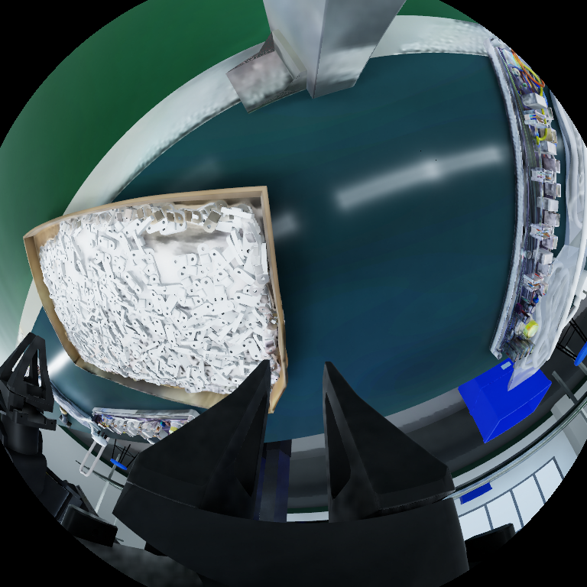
Along the viewing direction, how far away is the shallow open-top box near [177, 396], in centimetres? Answer in JSON.
Answer:
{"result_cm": 19.7}
Camera-to-power strip near [528, 249] range, in centimetres? Answer in JSON.
Answer:
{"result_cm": 12.6}
Measure the power strip near [528, 249] to the spot at pixel [368, 182], straight line. Answer in centimetres. Answer in JSON.
Answer:
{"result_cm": 17.3}
what's the gap in depth from the spot at pixel [229, 181] to the long narrow electronic strip near [109, 416]
Answer in centimetres. Answer in JSON.
Answer:
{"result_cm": 15.9}
From this vantage point, how far off is the spot at pixel [533, 241], in centimetres? Answer in JSON.
Answer:
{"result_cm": 12.1}
